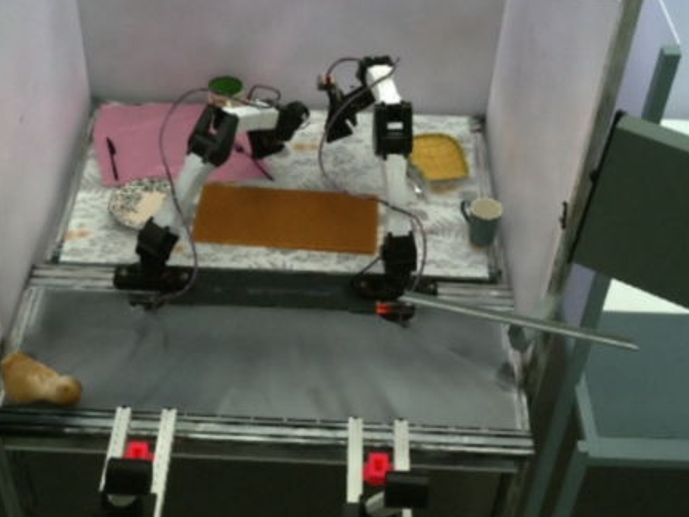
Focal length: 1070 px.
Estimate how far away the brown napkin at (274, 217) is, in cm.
287.9
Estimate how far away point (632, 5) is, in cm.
178.0
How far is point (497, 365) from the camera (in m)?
2.518
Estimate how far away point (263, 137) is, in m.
2.870
